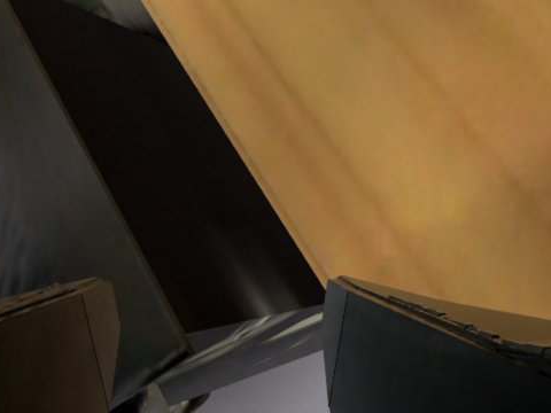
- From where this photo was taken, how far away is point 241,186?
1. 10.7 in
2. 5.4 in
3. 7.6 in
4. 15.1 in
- 4
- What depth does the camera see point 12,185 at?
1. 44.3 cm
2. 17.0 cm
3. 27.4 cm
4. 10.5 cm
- 3
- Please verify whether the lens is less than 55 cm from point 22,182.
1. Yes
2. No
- 1
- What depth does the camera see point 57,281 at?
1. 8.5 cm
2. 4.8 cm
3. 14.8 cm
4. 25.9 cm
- 4
